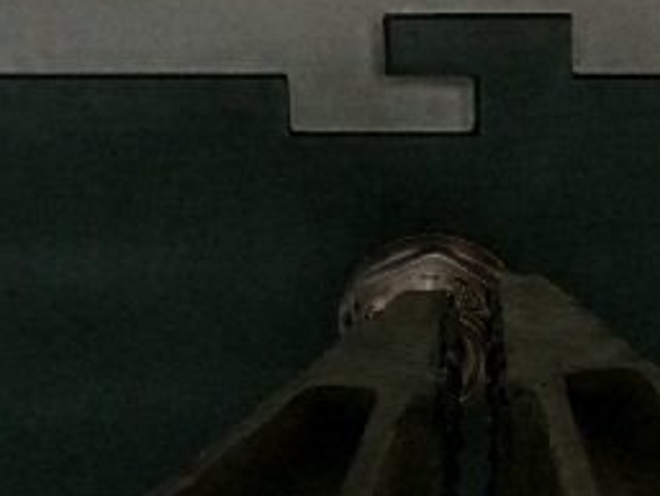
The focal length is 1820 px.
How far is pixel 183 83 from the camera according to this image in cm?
16.1

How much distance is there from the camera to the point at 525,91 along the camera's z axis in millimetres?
158

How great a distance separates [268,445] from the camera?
0.117m

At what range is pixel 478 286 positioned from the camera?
16.3cm

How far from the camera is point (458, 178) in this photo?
0.162m

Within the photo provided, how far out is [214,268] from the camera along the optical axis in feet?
0.551

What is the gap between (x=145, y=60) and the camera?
0.527 ft

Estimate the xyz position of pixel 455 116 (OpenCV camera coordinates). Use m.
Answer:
(0.011, -0.012, 0.160)

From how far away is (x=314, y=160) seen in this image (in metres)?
0.163

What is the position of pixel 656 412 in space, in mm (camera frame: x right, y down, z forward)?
(21, 11, 118)

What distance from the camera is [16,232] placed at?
0.553 feet

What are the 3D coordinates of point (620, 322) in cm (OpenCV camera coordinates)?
(2.7, 0.7, 16.6)
